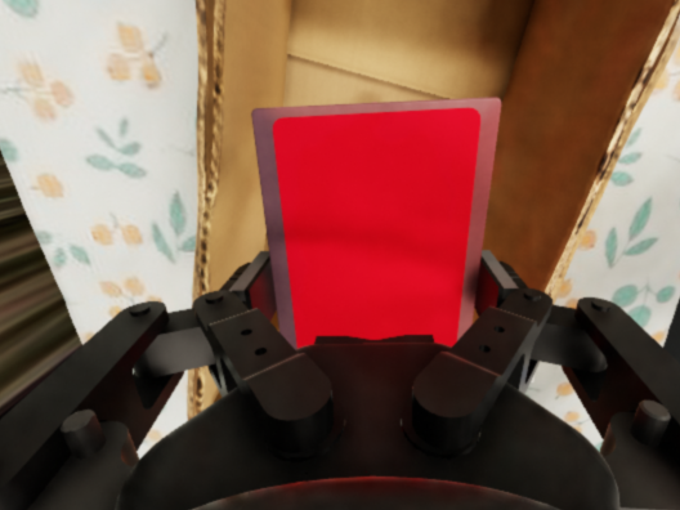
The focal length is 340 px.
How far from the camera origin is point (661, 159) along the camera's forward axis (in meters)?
0.29

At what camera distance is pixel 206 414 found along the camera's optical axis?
0.07 metres

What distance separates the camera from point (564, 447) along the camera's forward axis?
0.06 m

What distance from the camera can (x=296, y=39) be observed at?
0.29 metres

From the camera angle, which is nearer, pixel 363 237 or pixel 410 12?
pixel 363 237

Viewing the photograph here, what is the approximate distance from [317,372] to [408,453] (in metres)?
0.02

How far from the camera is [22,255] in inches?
24.26

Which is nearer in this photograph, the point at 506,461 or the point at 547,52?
the point at 506,461

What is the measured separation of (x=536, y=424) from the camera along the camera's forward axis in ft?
0.20

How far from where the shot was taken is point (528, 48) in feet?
0.84

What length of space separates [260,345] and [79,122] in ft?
1.24

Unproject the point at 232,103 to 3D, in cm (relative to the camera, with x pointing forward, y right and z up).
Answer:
(18.3, -5.2, 7.7)

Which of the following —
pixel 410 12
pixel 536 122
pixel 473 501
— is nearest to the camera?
pixel 473 501

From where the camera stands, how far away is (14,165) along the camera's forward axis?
0.38 meters

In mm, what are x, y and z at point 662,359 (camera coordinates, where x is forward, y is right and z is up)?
(69, 75, -24)

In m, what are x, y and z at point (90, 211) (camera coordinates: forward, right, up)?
(0.389, -0.246, 0.044)

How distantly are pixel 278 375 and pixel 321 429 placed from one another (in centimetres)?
1.3

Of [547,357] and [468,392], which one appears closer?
[468,392]

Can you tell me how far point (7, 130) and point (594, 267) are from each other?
0.60 metres

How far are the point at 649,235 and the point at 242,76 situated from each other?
0.42 meters

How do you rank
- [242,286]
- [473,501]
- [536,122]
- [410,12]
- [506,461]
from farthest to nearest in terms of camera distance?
[410,12] > [536,122] > [242,286] > [506,461] > [473,501]

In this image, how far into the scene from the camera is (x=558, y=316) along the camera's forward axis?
0.316 ft

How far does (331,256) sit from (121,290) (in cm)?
37.6
